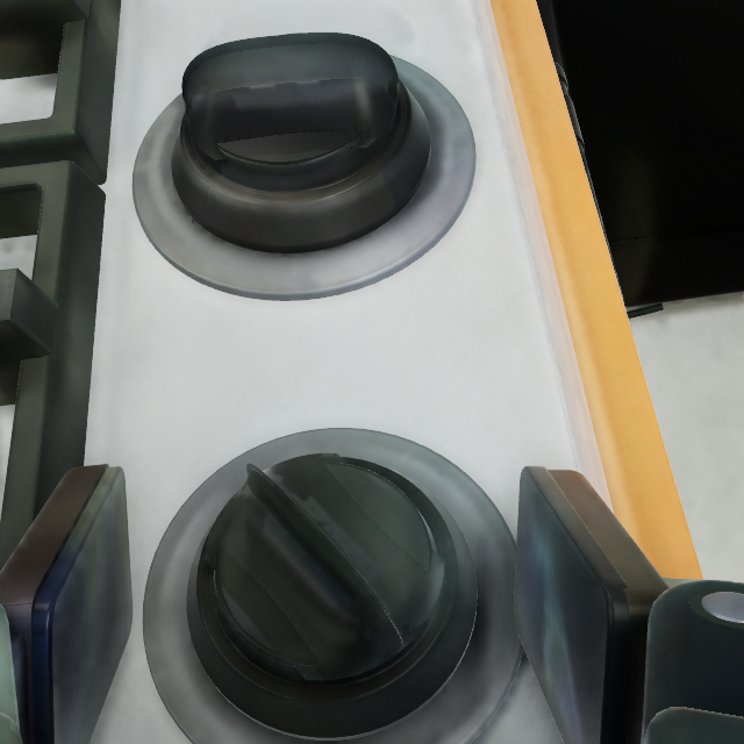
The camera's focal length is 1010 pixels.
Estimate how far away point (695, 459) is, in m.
0.78
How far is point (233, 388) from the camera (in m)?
0.15
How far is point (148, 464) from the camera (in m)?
0.15
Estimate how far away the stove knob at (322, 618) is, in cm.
12.3
